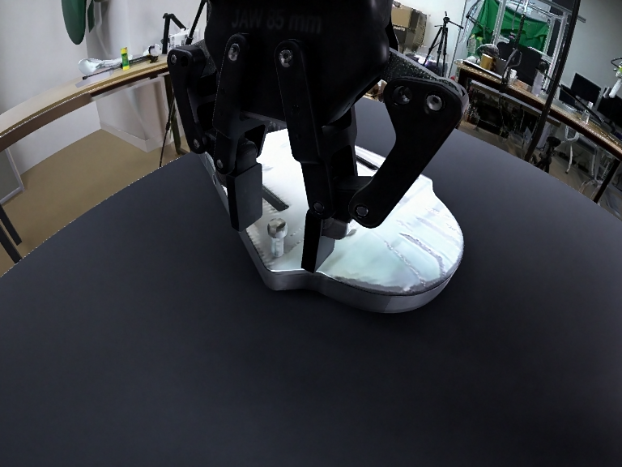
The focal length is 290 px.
Input: Estimate depth: the point at (530, 460).
A: 0.050 m
B: 0.094 m
Output: B
Input: The point at (429, 247) and the point at (541, 217): distance?
A: 0.106 m
B: 0.223 m
C: 0.154 m
D: 0.323 m
Output: B
Input: checking depth order, the point at (512, 217) or the point at (170, 54) nearer the camera?
A: the point at (170, 54)
B: the point at (512, 217)
Output: A
Input: Please compute the straight-line distance between the point at (512, 217) and the point at (170, 54).
A: 0.341 m
B: 0.189 m
C: 0.058 m
D: 0.105 m
Output: A
Input: Which of the point at (87, 252) and the point at (200, 328) is at the front, depth-wise?
A: the point at (87, 252)
B: the point at (200, 328)
Output: B
Input: Need depth of the point at (541, 217) from the camera.
A: 0.489 m
B: 0.089 m
C: 0.157 m
D: 0.277 m
Output: D
